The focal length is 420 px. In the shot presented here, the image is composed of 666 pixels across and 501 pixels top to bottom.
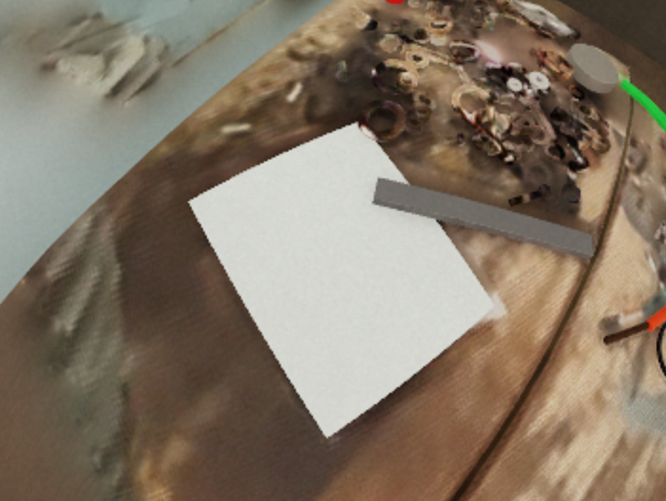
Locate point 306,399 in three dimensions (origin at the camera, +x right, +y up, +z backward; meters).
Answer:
(-0.016, -0.092, -0.247)

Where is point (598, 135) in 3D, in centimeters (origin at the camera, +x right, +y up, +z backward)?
(25.5, 10.7, -33.5)

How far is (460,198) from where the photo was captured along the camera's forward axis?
298mm

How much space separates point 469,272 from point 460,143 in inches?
4.36

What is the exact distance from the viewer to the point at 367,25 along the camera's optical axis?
1.248ft

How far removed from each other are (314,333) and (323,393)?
3.9cm

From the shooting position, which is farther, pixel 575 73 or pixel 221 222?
pixel 575 73

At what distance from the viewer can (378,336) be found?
26.2 cm

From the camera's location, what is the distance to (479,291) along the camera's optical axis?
280 mm

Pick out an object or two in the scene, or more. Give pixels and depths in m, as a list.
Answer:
- white rectangular sheet (359,327): 0.263 m

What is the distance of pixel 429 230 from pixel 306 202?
0.297 feet

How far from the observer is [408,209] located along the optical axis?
294mm

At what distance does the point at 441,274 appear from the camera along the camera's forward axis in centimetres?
28.2

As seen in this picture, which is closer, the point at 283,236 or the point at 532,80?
the point at 283,236

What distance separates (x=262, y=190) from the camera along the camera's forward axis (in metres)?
0.293

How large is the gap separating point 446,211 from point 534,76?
193 mm

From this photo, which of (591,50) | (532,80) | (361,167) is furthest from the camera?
(591,50)

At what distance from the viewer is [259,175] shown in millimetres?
297
